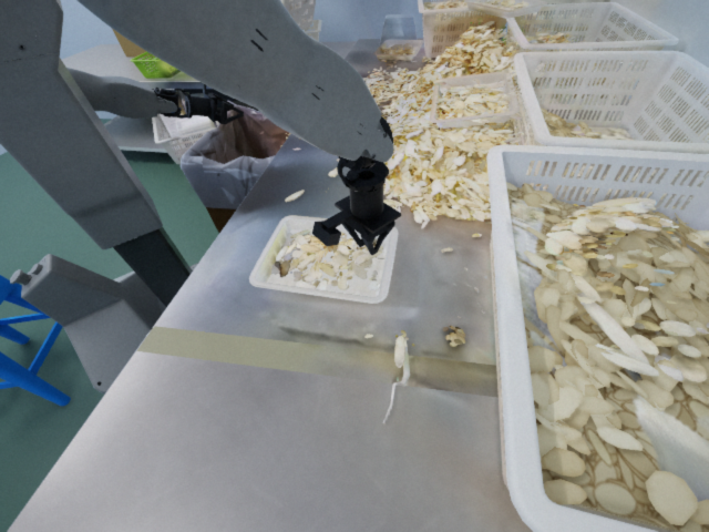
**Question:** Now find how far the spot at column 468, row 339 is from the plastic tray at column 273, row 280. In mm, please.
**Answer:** 379 mm

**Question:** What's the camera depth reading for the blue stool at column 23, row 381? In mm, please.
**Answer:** 1104 mm

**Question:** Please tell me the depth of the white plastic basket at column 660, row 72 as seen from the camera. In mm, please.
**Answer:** 824 mm

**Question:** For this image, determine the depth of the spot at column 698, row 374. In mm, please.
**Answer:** 323 mm

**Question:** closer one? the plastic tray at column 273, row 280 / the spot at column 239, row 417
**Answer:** the spot at column 239, row 417

